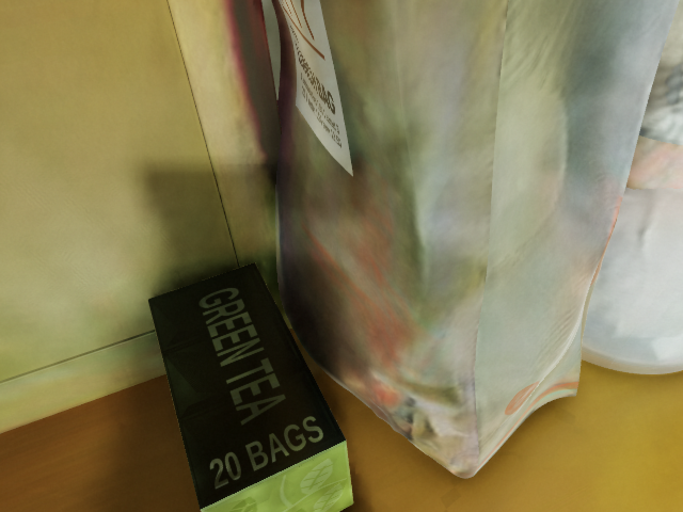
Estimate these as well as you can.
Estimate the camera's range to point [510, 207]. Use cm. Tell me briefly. Somewhere near 18.4cm.
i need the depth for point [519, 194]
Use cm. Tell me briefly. 18.7cm from the camera.
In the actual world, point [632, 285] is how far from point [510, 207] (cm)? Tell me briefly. Looks like 13.3cm.
